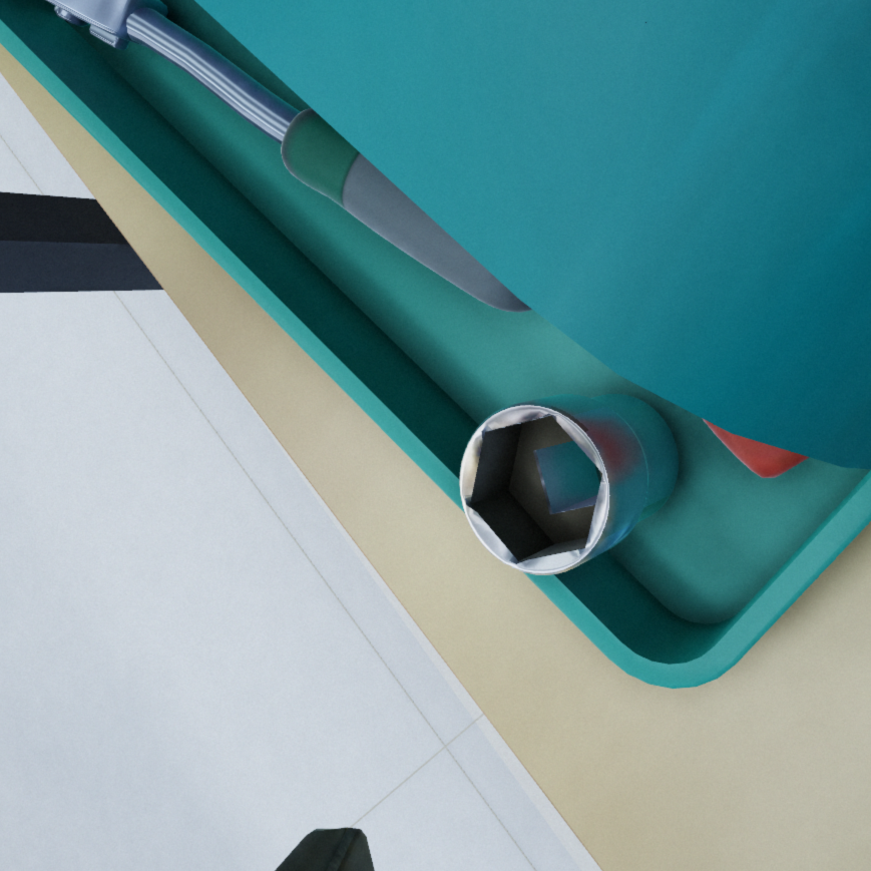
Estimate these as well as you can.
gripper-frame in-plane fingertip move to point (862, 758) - 4 centimeters to the right, 9 centimeters down.
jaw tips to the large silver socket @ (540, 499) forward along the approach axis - 11 centimeters.
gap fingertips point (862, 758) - 13 centimeters.
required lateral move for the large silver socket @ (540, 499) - Left.
